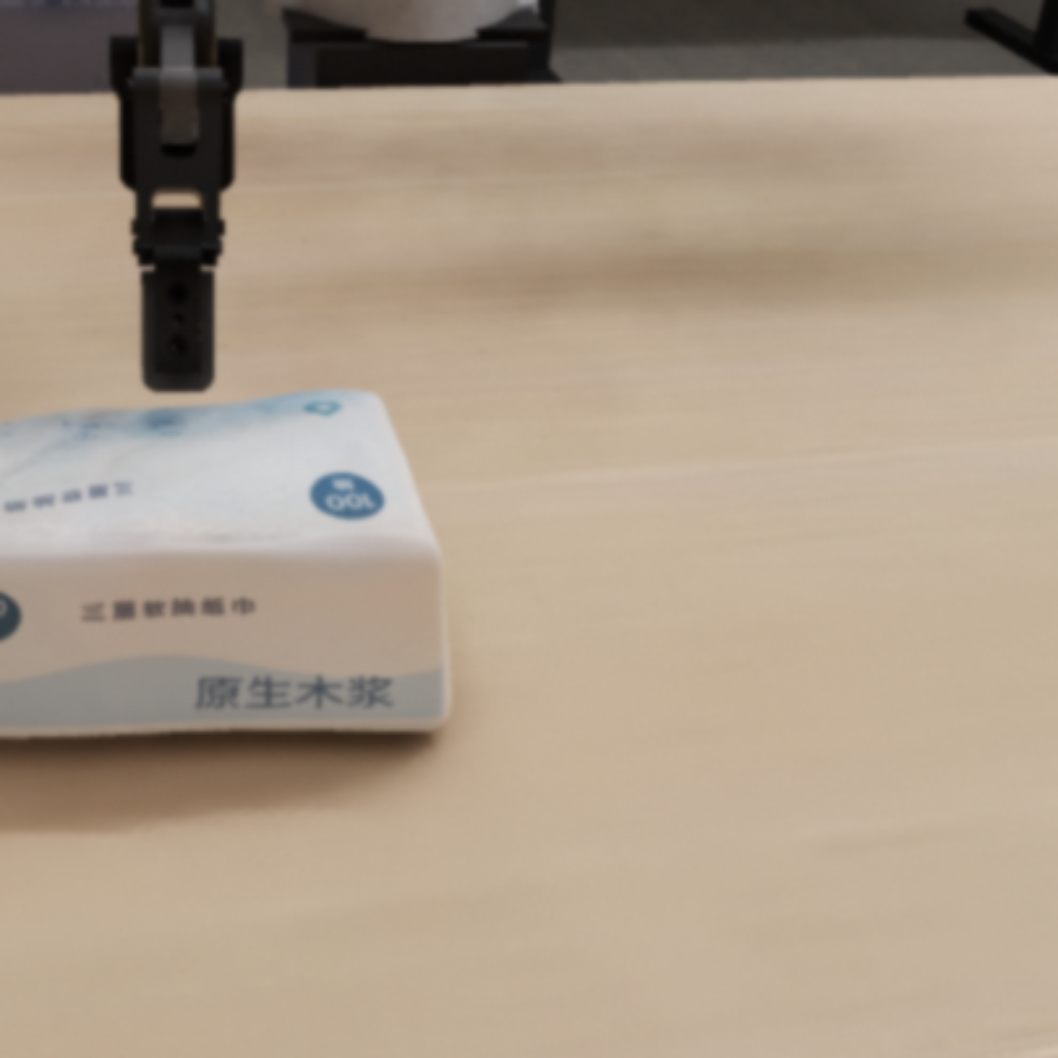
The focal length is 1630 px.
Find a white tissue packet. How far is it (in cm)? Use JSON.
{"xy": [69, 529], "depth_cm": 44.0}
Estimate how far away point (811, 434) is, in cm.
64.9
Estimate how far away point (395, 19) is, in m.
1.045
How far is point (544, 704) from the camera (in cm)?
49.8
